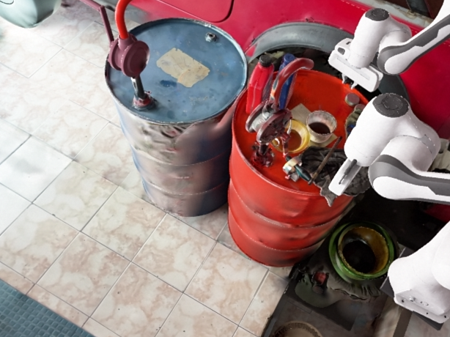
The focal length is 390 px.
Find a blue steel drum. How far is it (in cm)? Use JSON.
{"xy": [167, 100], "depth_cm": 151.9}
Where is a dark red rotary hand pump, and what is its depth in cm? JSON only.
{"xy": [270, 126], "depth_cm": 114.1}
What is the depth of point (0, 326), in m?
1.86
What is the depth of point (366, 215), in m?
2.30
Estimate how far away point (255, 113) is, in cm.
115.7
